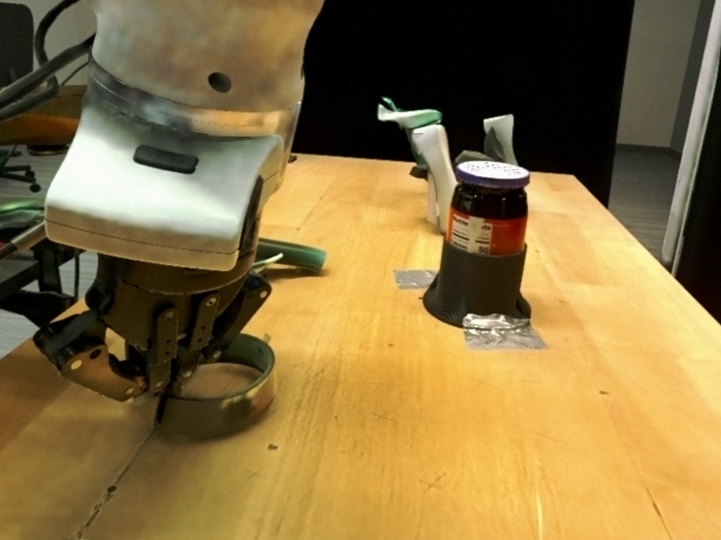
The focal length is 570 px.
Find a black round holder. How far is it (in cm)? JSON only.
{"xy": [454, 291], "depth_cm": 51.4}
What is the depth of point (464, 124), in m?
1.14
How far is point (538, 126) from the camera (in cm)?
111.2
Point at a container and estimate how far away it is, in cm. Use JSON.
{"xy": [495, 224], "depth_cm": 48.7}
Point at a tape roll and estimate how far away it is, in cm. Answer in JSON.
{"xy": [231, 410], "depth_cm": 34.8}
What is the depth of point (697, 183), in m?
1.15
